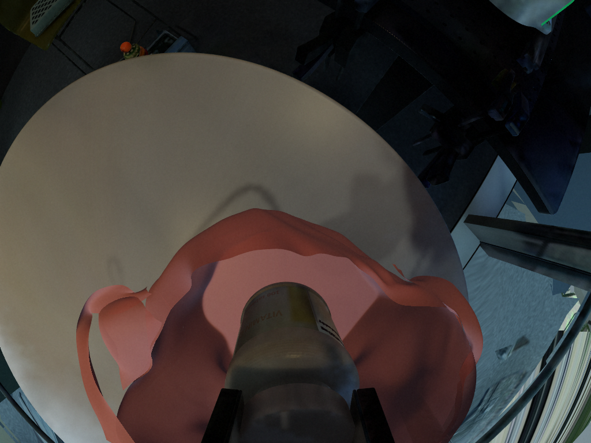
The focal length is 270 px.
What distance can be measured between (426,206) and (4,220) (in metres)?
0.623

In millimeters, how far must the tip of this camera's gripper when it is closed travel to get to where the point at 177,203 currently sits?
234

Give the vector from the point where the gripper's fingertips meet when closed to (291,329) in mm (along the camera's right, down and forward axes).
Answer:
(-2, -23, 21)

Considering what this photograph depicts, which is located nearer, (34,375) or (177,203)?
(177,203)

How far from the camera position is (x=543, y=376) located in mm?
440

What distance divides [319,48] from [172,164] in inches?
8.70

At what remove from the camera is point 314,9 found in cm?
120.6

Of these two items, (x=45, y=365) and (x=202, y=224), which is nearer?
(x=202, y=224)

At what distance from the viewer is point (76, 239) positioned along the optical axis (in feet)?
0.858

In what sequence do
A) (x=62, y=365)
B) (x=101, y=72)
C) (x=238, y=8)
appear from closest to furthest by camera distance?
(x=101, y=72), (x=62, y=365), (x=238, y=8)

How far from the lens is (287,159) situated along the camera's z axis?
0.254 metres

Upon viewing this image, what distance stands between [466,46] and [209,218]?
1.195 ft

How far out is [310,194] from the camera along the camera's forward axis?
258mm

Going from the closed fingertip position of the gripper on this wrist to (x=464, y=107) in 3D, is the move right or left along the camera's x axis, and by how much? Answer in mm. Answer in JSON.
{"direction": "right", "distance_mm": 206}

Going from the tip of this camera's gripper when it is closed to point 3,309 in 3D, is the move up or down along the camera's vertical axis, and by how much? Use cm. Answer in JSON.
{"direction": "down", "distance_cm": 10.5}

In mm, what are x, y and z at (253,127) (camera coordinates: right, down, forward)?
(-42, -92, 251)

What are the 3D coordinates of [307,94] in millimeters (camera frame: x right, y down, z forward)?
(12, -126, 248)

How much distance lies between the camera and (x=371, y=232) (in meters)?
0.262

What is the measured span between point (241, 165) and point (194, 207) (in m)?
0.064

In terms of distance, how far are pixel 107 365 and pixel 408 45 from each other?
578mm

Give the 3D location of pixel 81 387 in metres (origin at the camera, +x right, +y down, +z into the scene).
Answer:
(-0.361, 0.281, 0.288)

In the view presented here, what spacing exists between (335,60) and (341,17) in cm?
7.9

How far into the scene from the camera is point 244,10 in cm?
120.7

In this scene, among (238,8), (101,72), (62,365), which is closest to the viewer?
(101,72)

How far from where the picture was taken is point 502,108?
7.88 inches

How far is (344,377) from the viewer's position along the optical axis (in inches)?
3.42
